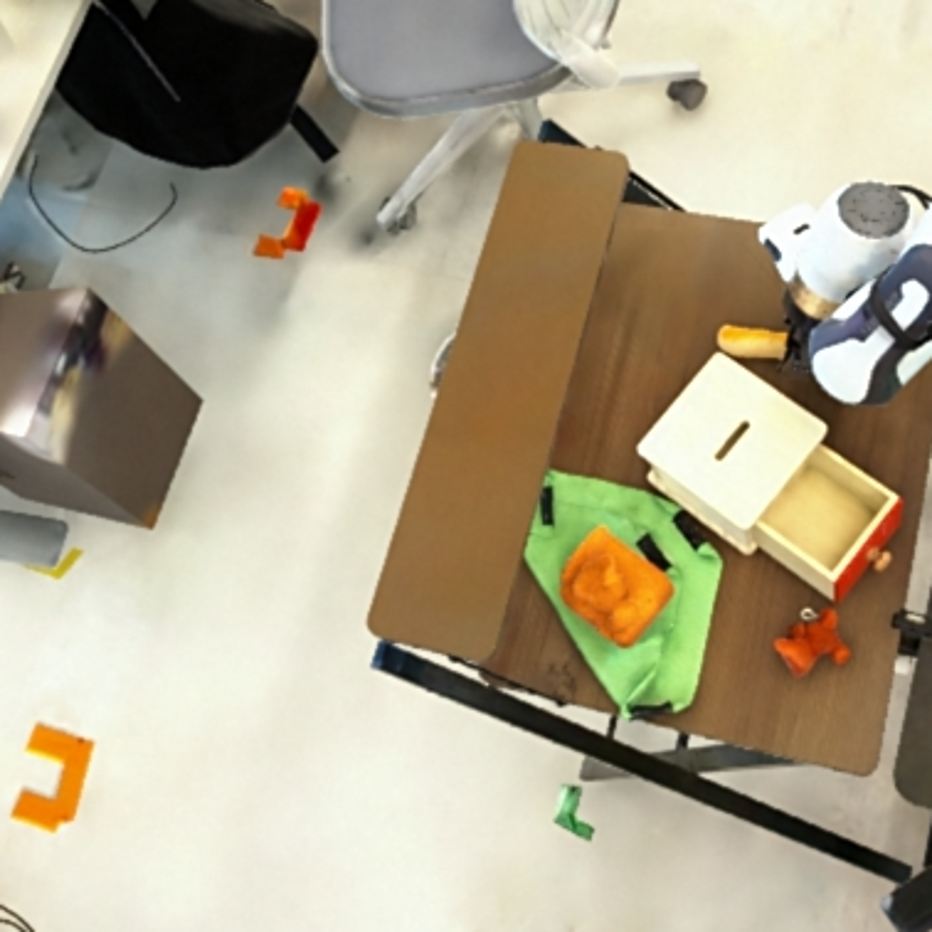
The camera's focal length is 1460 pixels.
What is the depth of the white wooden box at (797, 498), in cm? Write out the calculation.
Real span ≈ 28.4 cm
Edges: (673, 405), (887, 565)
Apparent span = √((887 - 673)² + (565 - 405)²) = 267 px
Distance from the camera = focal length × real span / apparent span = 1460 × 28.4 / 267 = 155.3 cm
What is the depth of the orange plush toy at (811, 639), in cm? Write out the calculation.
Real span ≈ 6.6 cm
Edges: (779, 652), (835, 631)
Apparent span = √((835 - 779)² + (652 - 631)²) = 60 px
Distance from the camera = focal length × real span / apparent span = 1460 × 6.6 / 60 = 160.6 cm
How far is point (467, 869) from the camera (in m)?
2.25
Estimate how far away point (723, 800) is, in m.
1.88
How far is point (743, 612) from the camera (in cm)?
162.8
